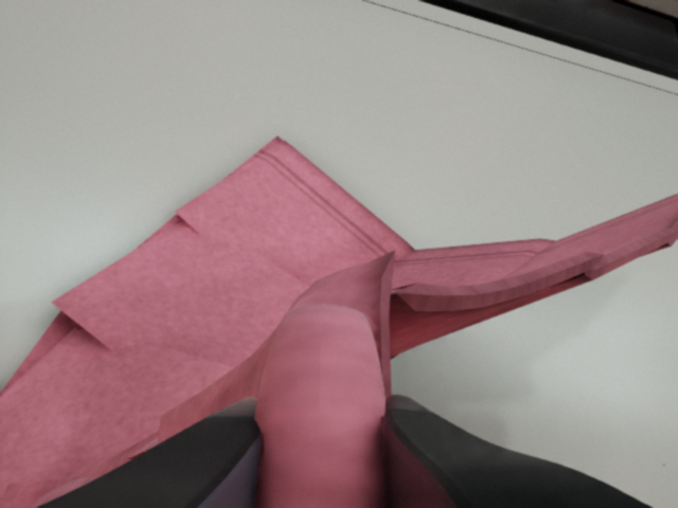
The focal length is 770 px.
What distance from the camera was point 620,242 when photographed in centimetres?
25.6

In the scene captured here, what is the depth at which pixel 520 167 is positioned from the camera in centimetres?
45.8

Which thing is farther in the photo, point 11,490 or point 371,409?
point 11,490

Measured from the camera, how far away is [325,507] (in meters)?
0.063

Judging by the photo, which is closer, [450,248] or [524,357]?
[450,248]

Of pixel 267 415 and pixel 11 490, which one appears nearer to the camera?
pixel 267 415

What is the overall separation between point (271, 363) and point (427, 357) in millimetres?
314

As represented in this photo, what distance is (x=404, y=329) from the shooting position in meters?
0.131

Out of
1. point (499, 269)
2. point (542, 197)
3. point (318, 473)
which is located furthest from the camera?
point (542, 197)

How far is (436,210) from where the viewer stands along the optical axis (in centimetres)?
42.1

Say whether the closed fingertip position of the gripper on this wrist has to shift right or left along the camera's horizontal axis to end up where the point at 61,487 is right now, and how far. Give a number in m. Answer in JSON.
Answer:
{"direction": "left", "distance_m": 0.079}

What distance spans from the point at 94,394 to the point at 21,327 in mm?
57

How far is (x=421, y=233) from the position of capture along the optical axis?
41.1 centimetres

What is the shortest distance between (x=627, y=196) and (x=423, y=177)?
0.479 ft

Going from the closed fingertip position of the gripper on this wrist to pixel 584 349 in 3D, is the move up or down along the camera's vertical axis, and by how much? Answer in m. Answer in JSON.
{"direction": "down", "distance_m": 0.031}

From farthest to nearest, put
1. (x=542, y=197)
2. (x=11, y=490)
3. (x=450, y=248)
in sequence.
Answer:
1. (x=542, y=197)
2. (x=450, y=248)
3. (x=11, y=490)

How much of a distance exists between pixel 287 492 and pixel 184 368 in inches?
8.76

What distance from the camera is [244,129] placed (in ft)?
1.297

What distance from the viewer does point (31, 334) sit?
1.035ft

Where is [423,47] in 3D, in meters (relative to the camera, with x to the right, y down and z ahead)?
(0.051, -0.126, 0.468)

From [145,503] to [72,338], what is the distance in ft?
0.916

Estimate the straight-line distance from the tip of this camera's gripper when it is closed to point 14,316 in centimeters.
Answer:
26.6

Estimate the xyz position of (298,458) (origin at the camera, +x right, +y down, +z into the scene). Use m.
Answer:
(-0.003, 0.017, 0.065)

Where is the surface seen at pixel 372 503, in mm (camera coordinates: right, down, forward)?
(3, 21, 65)

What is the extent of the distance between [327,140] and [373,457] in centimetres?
35.5

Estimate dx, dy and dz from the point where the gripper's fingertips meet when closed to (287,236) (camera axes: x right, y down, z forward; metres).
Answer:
(-0.022, -0.030, 0.273)

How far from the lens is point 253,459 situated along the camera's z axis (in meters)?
0.065
